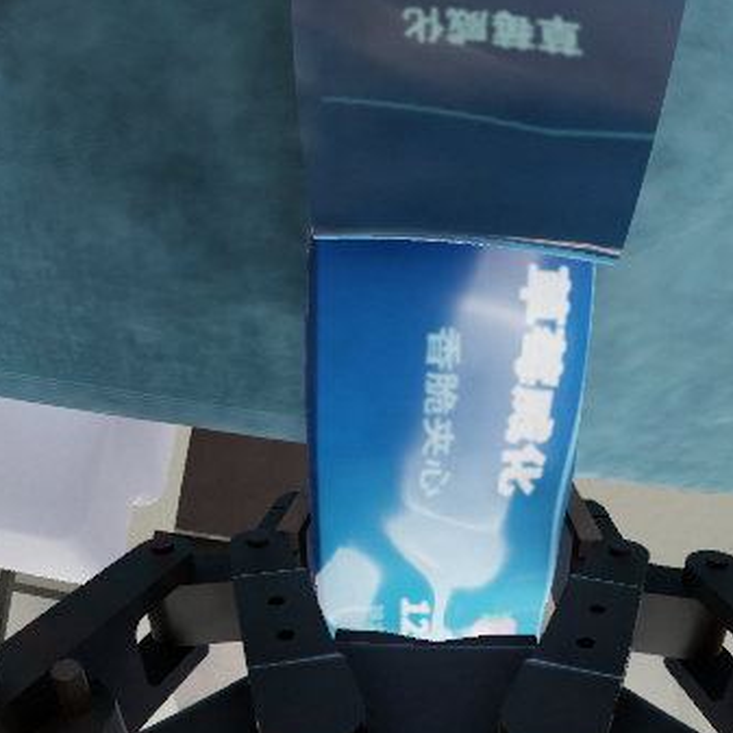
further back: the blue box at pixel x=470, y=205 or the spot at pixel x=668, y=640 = spot at pixel x=668, y=640
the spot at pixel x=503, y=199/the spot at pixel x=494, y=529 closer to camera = spot at pixel x=503, y=199
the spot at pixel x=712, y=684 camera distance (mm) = 88
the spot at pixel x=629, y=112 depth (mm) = 61
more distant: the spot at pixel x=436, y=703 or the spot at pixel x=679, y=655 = spot at pixel x=679, y=655
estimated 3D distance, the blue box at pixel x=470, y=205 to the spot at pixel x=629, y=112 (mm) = 24
